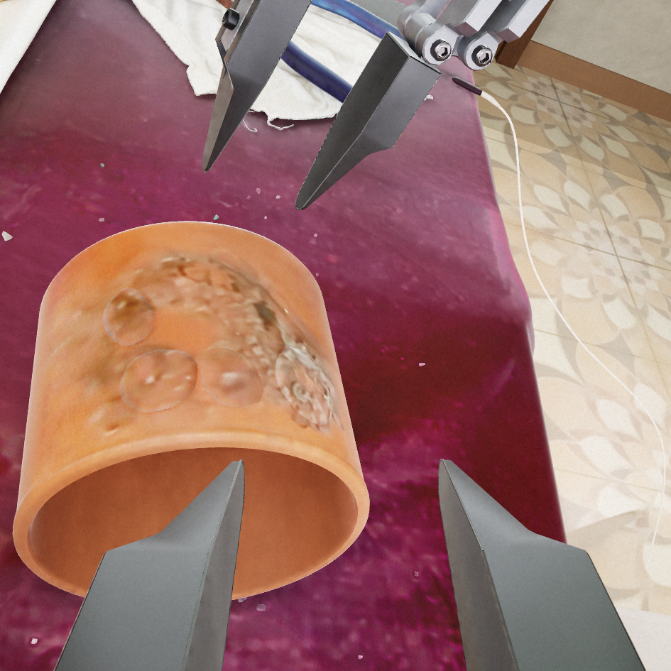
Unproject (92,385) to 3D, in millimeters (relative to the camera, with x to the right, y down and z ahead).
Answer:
(-74, 15, 244)

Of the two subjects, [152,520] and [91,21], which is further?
[91,21]

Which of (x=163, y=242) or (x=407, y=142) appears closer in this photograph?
(x=163, y=242)

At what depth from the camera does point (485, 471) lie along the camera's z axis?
416 mm

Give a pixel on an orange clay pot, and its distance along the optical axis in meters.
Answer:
(253, 290), 0.273 meters

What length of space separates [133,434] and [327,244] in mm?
281

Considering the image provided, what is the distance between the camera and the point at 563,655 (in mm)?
76

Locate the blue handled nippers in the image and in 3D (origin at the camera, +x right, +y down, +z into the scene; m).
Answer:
(322, 80), at (-0.009, -0.182, 0.572)

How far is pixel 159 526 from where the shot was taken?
32.4cm

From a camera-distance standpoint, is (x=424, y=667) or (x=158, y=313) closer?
(x=158, y=313)

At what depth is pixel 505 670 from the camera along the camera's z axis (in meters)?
0.079

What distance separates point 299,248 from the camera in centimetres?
47.8

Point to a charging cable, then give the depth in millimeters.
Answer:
(478, 90), 690 millimeters

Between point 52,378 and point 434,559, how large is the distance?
0.198 metres

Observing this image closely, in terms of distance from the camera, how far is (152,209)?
17.88 inches

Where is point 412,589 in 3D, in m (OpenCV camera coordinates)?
(0.035, 0.113, 0.355)

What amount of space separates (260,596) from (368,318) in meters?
0.184

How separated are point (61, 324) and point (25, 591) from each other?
10.4 centimetres

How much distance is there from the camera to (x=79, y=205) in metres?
0.436

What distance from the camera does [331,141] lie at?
0.254 meters
